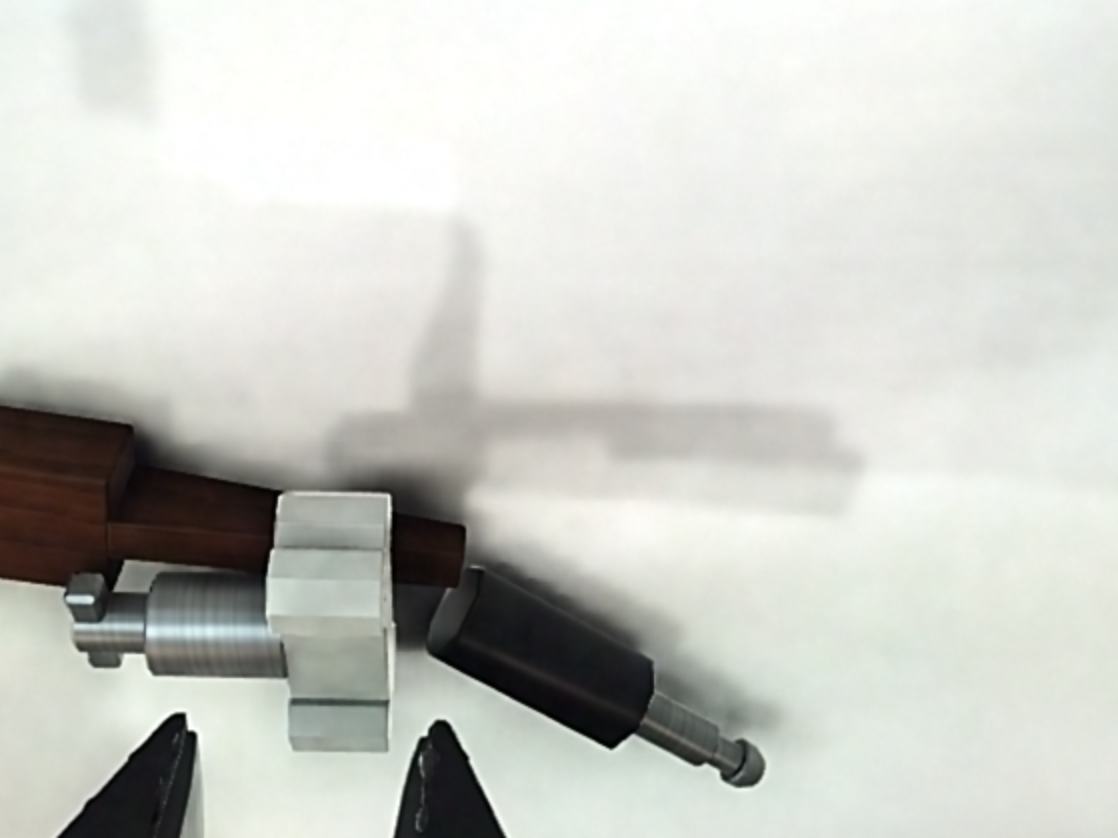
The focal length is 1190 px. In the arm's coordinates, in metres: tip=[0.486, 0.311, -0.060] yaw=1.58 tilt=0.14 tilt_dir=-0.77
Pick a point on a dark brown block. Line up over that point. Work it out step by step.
Dark brown block: at (93, 507)
Going straight down, the gripper lands at: (347, 632)
Offset right in the picture ~ -0.031 m
Offset up in the picture ~ 0.005 m
Picture right, in the arm's axes = (cos(yaw), sin(yaw)) = (cos(1.58), sin(1.58)) = (-0.009, 1.000)
Picture up, in the arm's axes = (-sin(yaw), cos(yaw)) = (-1.000, -0.009)
Move = offset right * picture right + offset up * picture up = -0.031 * (-0.009, 1.000) + 0.005 * (-1.000, -0.009) = (-0.005, -0.031) m
New position = tip + move = (0.486, 0.311) + (-0.005, -0.031) = (0.481, 0.280) m
Length of the move = sqrt((-0.005)**2 + (-0.031)**2) = 0.031 m
Lined up already (within 0.02 m)? 0.031 >= 0.02, so no
